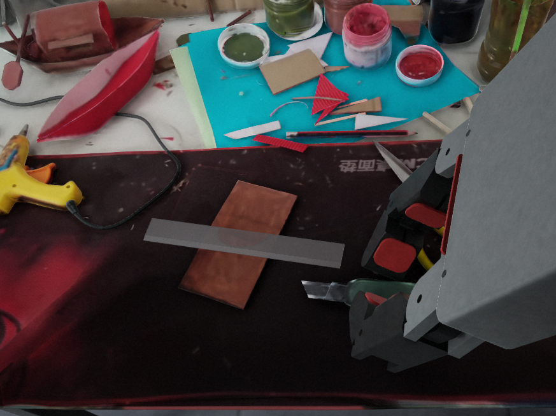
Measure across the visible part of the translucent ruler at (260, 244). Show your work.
Actual size ≈ 20.9 cm
Edges: (147, 228), (342, 256)
Apparent size = √((342 - 147)² + (256 - 228)²) = 197 px
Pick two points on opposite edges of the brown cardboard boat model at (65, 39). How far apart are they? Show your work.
Actual size ≈ 18.8 cm
Edges: (9, 54), (150, 17)
Apparent size = √((150 - 9)² + (54 - 17)²) = 146 px
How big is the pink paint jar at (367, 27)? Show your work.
Actual size ≈ 7.8 cm
Edges: (367, 3), (367, 70)
Apparent size = 70 - 3 = 67 px
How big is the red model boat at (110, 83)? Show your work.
Actual size ≈ 18.7 cm
Edges: (52, 140), (159, 38)
Apparent size = √((159 - 52)² + (140 - 38)²) = 148 px
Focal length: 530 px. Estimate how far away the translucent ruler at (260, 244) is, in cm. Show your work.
Distance = focal length × actual size / apparent size = 530 × 20.9 / 197 = 56.2 cm
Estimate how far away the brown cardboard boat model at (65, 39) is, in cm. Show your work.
Distance = focal length × actual size / apparent size = 530 × 18.8 / 146 = 68.2 cm
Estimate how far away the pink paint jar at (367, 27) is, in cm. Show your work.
Distance = focal length × actual size / apparent size = 530 × 7.8 / 67 = 61.7 cm
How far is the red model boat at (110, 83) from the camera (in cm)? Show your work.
Distance = focal length × actual size / apparent size = 530 × 18.7 / 148 = 67.0 cm
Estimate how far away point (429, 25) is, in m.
0.69
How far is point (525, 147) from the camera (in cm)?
27.8
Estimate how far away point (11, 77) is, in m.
0.67
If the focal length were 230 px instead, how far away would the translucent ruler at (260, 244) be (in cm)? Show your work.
Distance = focal length × actual size / apparent size = 230 × 20.9 / 197 = 24.4 cm
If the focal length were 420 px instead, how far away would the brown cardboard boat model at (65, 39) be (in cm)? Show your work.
Distance = focal length × actual size / apparent size = 420 × 18.8 / 146 = 54.1 cm
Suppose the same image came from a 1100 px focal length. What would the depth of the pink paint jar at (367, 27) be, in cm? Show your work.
Distance = focal length × actual size / apparent size = 1100 × 7.8 / 67 = 128.1 cm
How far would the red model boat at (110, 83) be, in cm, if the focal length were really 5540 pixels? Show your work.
Distance = focal length × actual size / apparent size = 5540 × 18.7 / 148 = 700.0 cm
